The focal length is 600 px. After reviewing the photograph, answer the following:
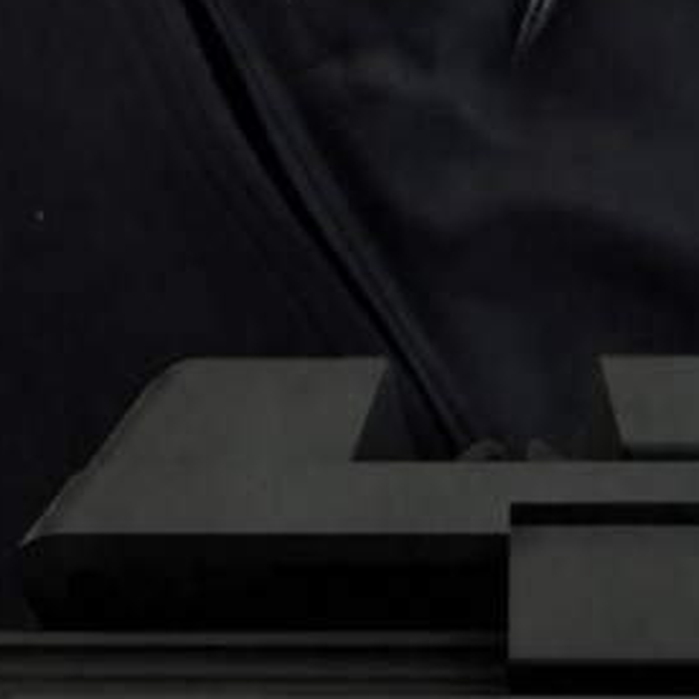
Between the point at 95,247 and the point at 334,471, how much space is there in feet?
0.521

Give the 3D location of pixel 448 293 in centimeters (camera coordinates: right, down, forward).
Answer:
(2.8, -1.7, 16.7)

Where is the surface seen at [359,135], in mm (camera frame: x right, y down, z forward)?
(3, -58, 157)

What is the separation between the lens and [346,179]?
0.553 feet

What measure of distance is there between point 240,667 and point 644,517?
26mm

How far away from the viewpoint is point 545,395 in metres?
0.171

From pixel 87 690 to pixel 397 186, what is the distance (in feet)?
0.426

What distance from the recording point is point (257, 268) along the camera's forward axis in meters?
0.176

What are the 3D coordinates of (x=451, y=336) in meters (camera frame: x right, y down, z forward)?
(0.030, -0.005, 0.170)

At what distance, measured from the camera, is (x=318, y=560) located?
0.142 feet

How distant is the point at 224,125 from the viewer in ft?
0.529

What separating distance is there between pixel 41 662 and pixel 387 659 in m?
0.021

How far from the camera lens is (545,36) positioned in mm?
146

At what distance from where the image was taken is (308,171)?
0.167 metres

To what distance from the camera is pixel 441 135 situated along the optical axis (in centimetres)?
15.1

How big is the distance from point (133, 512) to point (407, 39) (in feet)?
0.456

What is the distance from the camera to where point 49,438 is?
0.660 ft

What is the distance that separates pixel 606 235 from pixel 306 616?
0.124 m
